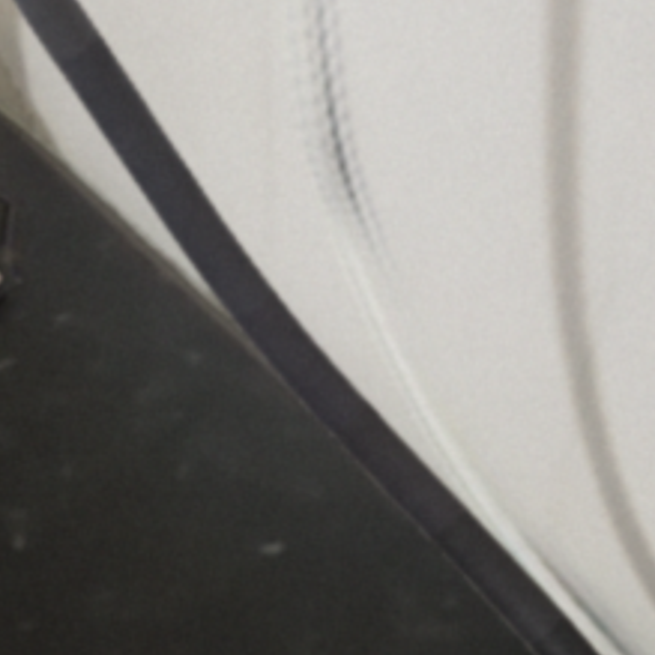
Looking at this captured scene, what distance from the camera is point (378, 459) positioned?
1.177ft

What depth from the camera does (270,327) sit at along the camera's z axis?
348mm

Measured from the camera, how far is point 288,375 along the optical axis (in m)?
0.35

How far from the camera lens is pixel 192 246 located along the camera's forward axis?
1.118 feet

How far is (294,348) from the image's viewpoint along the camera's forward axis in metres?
0.35

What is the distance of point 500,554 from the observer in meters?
0.36

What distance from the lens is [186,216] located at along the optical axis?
0.34m

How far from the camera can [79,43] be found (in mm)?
317

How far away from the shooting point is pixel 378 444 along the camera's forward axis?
14.10 inches
